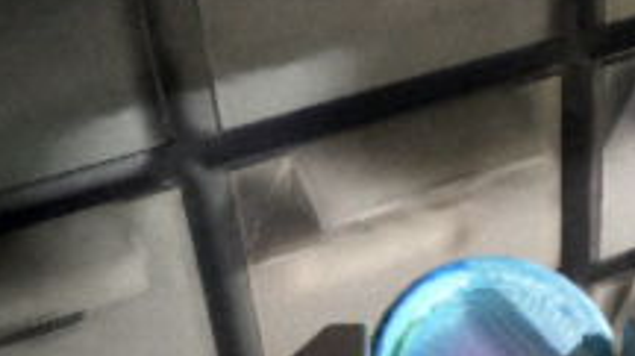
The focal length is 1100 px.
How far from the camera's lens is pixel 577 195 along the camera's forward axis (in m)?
0.15

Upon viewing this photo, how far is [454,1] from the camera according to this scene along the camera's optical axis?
132mm

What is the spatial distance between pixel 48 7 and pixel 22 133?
14 mm

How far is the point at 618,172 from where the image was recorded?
0.503 feet

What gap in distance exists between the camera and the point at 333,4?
127mm

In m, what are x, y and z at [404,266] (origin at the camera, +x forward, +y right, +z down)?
(0.148, 0.012, 0.012)

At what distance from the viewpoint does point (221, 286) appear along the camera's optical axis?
138 millimetres

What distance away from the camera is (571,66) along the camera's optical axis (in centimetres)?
14.4

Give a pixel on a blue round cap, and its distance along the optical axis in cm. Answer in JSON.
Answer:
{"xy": [457, 339], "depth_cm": 10.6}

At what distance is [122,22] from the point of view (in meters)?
0.12

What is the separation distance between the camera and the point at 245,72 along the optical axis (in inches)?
4.96

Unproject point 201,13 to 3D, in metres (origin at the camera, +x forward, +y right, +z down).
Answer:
(0.121, -0.012, -0.018)
